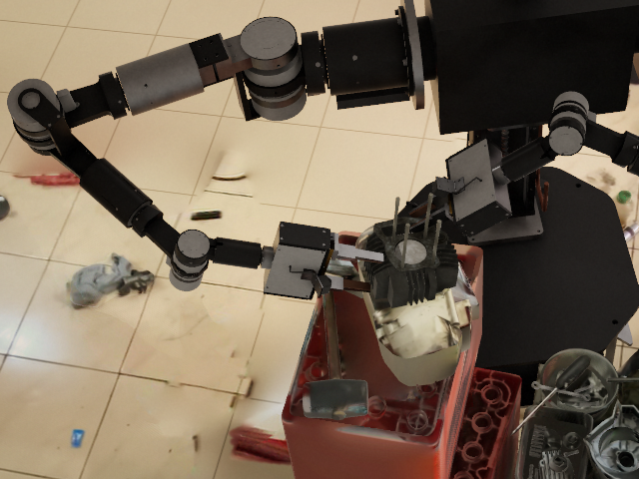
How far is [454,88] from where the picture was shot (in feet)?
6.984

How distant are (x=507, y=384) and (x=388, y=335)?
0.434m

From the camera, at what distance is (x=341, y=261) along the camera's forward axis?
2.171 m

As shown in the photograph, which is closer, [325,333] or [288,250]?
[288,250]

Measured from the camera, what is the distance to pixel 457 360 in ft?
6.832

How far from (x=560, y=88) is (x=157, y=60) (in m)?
0.684

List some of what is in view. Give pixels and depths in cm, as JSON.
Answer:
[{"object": "grey rag", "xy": [118, 269], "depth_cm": 327.6}, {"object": "dark grey rubber mallet", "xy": [327, 403], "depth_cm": 204.9}]

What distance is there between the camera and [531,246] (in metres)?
2.828

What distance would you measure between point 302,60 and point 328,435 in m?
0.637

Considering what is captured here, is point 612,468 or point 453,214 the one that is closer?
point 453,214

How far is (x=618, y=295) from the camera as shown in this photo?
107.36 inches

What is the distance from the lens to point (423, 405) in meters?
2.096

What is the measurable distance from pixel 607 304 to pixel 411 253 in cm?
81.4

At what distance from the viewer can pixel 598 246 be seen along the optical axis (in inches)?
110.59

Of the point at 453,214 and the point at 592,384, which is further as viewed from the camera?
the point at 592,384

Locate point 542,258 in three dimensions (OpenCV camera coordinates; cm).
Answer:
(49.7, 4.3, 280.5)

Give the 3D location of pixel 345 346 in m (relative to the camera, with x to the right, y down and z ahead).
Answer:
(0.046, 0.186, 2.179)

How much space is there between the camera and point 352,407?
6.724 ft
